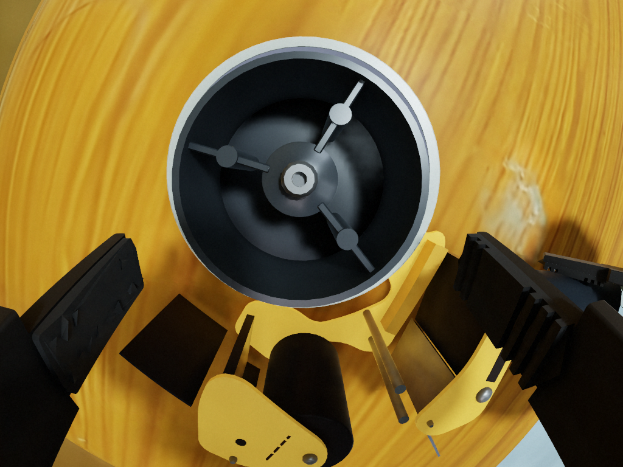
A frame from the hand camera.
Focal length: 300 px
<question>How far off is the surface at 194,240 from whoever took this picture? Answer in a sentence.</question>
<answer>In this image, the depth of the surface at 194,240 is roughly 8.3 cm.</answer>
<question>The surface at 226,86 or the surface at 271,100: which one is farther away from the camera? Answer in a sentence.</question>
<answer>Of the surface at 226,86 and the surface at 271,100, the camera is farther from the surface at 271,100.</answer>
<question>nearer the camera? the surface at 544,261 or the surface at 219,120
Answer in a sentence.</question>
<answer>For the surface at 544,261 versus the surface at 219,120, closer to the camera is the surface at 219,120.</answer>
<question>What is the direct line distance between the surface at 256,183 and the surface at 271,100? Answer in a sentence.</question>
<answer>The surface at 271,100 lies at a distance from the surface at 256,183 of about 3.5 cm.</answer>
